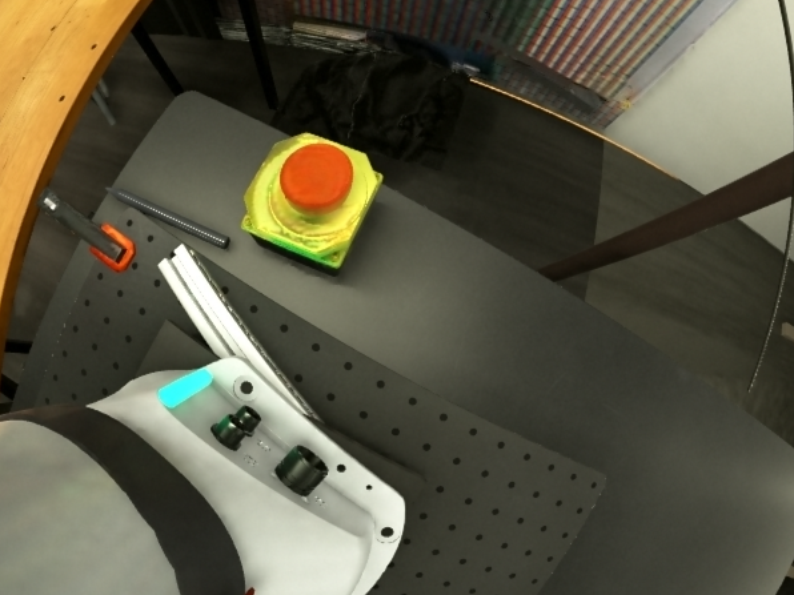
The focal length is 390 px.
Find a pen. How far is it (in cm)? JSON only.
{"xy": [207, 232], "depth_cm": 28.1}
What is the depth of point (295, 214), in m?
0.225
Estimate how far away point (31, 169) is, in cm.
30.4
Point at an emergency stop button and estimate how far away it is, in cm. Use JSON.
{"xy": [304, 176], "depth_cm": 20.3}
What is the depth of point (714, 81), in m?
0.858
